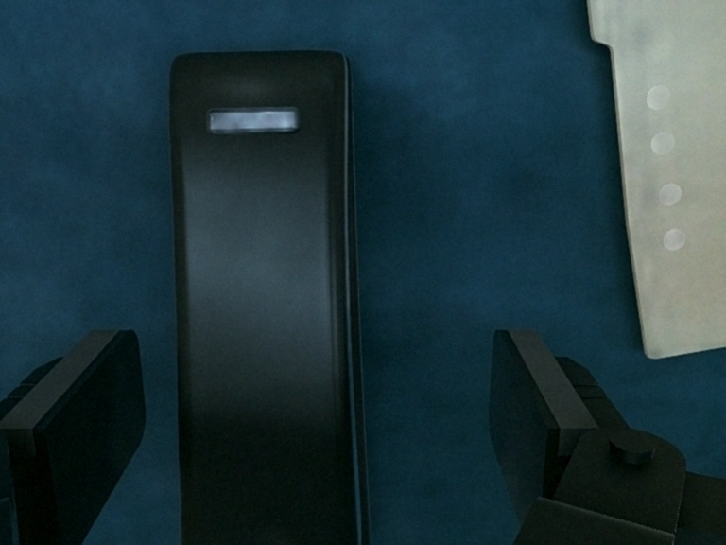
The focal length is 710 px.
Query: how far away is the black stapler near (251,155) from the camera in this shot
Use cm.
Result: It's about 10.4 centimetres away.
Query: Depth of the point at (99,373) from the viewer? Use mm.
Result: Its depth is about 109 millimetres.
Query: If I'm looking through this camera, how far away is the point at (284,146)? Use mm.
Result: 104 millimetres or so.
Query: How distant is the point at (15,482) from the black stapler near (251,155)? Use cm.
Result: Approximately 5.3 centimetres.
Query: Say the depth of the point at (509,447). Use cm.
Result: The depth is 11.3 centimetres.
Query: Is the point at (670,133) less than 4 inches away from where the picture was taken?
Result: no
